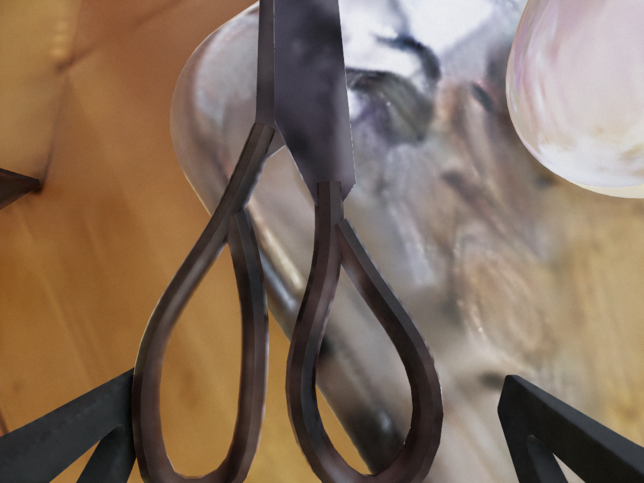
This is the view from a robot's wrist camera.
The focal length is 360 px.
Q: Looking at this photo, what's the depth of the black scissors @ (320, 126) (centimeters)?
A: 9.6
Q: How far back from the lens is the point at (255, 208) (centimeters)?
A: 10.5
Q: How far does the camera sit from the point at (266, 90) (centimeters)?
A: 10.0
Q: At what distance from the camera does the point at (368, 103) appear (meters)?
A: 0.155
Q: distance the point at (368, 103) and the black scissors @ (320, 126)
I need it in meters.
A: 0.069
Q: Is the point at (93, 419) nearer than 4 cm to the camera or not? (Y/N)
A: N
